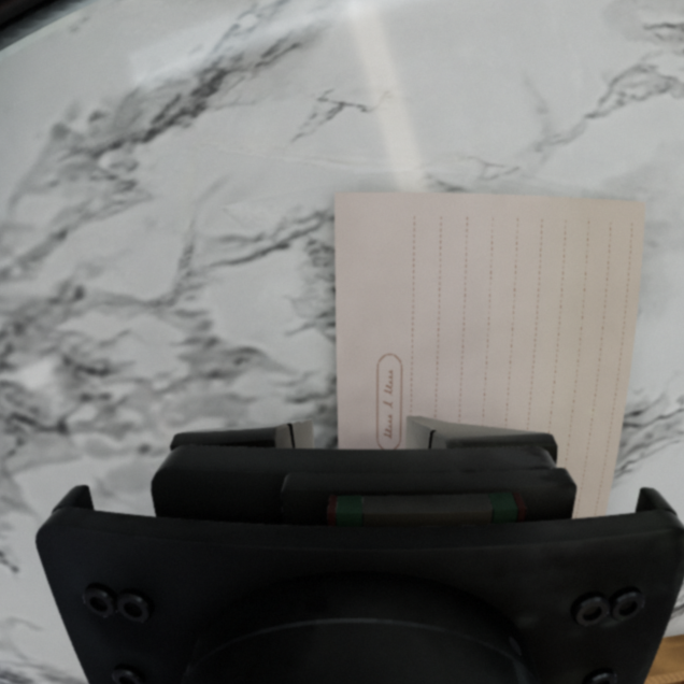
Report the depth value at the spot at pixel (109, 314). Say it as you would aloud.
One hundred ninety-one millimetres.
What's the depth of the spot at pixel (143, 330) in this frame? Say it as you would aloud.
One hundred ninety-two millimetres.
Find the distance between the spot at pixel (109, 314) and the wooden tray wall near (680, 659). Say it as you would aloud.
Two hundred ninety-two millimetres.
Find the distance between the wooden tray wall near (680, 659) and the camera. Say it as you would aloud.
Two hundred nine millimetres.
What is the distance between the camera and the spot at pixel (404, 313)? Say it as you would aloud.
One hundred eighty-three millimetres.
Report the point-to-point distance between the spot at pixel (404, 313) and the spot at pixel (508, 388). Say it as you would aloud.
Forty-five millimetres.
